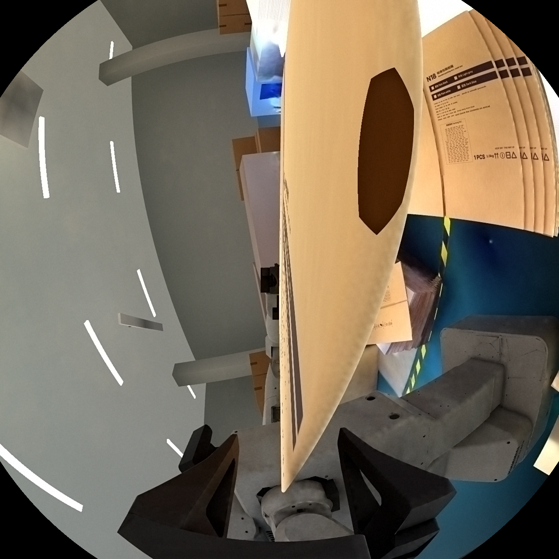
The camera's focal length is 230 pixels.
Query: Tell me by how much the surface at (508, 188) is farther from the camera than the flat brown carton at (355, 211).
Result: 0.215 m
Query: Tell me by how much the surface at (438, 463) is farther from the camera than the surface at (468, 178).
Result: 0.117 m
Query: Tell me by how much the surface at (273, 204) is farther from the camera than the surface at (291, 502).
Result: 0.769 m
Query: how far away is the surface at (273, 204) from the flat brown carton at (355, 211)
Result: 1.106 m
